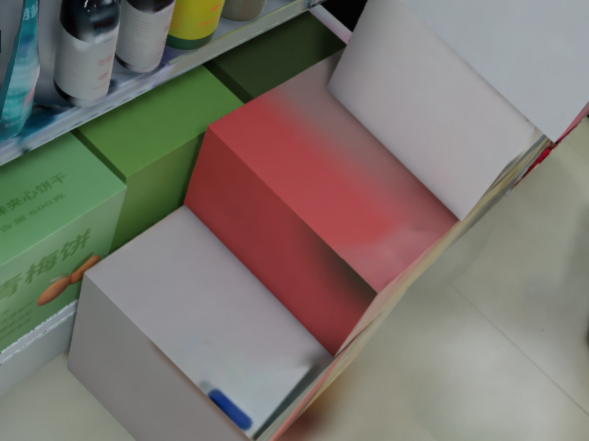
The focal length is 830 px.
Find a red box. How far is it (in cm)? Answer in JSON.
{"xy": [299, 224], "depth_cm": 104.8}
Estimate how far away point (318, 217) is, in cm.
105.0
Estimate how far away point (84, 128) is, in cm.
107.9
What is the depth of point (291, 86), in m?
1.17
